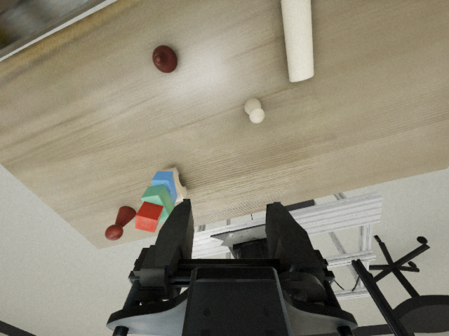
Out of the natural wood cylinder seen at (295, 45) and the blue block seen at (170, 180), closest to the camera is the natural wood cylinder.
Out of the natural wood bridge block seen at (180, 190) and the red cube seen at (147, 222), closest to the camera is the red cube.
The real width of the red cube seen at (147, 222) is roughly 34 mm.
